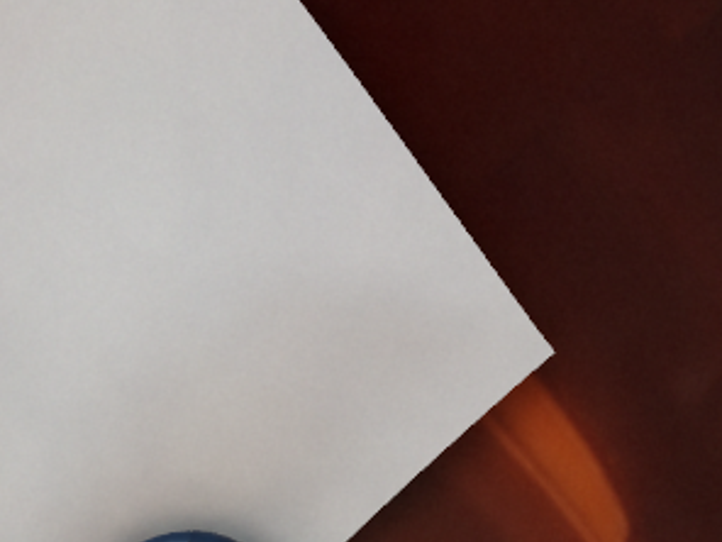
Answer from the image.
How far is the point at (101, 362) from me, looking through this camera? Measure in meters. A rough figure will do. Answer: 0.13 m
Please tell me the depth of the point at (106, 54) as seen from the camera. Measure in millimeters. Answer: 121 mm
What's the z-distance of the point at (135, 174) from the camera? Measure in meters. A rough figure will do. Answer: 0.13 m
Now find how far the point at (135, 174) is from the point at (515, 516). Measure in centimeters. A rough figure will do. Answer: 10 cm
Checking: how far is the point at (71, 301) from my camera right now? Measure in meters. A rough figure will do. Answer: 0.13 m
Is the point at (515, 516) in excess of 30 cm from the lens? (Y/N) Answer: N
